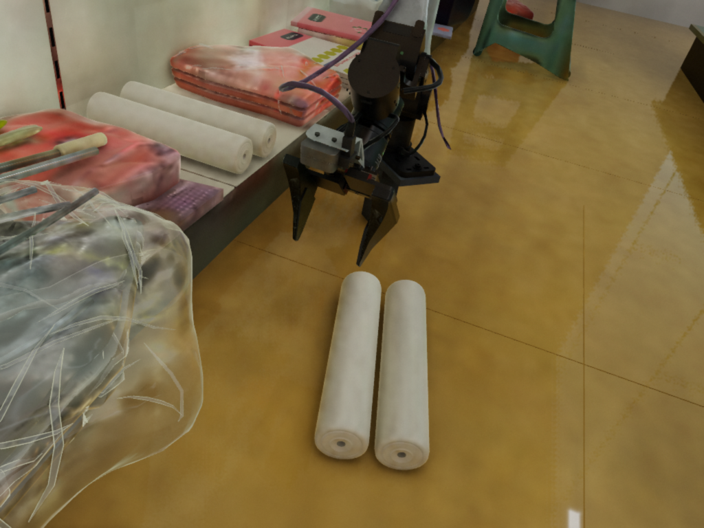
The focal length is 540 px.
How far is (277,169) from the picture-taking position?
1.02 meters

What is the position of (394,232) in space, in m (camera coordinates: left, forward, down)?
(-0.082, 1.037, -0.061)

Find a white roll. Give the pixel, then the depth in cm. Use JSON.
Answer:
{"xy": [335, 416], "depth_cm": 60.0}

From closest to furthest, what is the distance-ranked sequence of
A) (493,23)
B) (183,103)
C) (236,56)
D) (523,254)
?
1. (183,103)
2. (523,254)
3. (236,56)
4. (493,23)

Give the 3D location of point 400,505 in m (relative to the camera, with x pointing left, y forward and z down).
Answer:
(-0.053, 0.592, 0.264)

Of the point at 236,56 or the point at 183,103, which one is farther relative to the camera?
the point at 236,56

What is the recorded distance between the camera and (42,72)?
33.12 inches

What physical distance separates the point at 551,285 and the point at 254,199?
55.6cm

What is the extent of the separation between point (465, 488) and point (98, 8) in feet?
3.04

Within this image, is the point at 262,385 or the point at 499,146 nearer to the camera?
the point at 262,385

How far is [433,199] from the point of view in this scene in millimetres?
1166

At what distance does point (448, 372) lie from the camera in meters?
0.76

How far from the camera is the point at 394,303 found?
0.78 metres

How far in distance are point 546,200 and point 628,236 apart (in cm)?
18.9

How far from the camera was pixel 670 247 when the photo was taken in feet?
3.82

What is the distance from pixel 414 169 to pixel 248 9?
77.8 cm

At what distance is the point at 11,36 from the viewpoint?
2.530 ft

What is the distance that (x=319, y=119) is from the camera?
115.0cm

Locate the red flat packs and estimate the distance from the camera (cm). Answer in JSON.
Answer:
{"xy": [284, 117], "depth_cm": 109.9}
